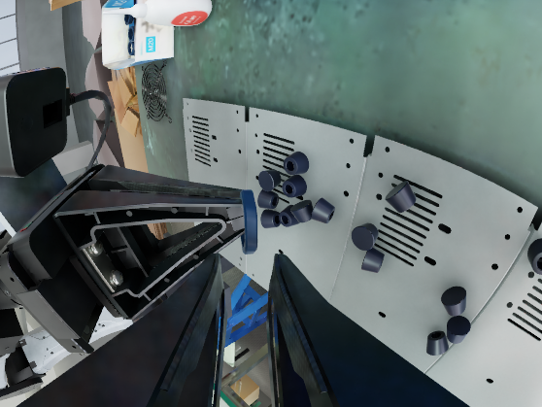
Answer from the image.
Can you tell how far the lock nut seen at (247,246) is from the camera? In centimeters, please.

10.2 cm.

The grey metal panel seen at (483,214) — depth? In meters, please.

0.123 m.

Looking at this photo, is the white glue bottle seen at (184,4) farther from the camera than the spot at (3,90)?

Yep.

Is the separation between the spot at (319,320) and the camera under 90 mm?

Yep.

